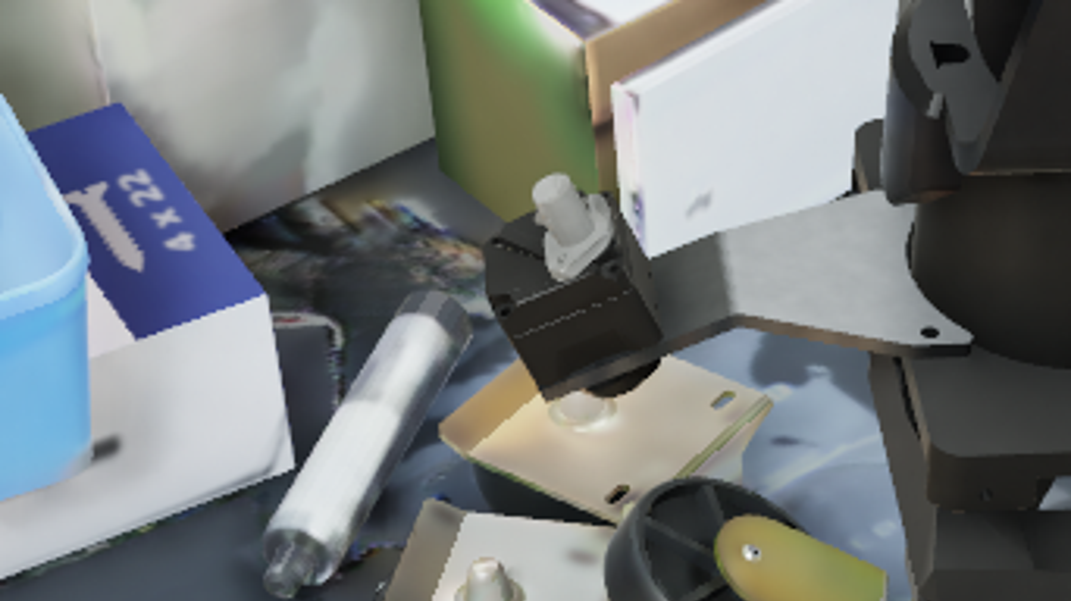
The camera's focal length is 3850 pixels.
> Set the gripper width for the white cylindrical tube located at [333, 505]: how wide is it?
about 17 mm
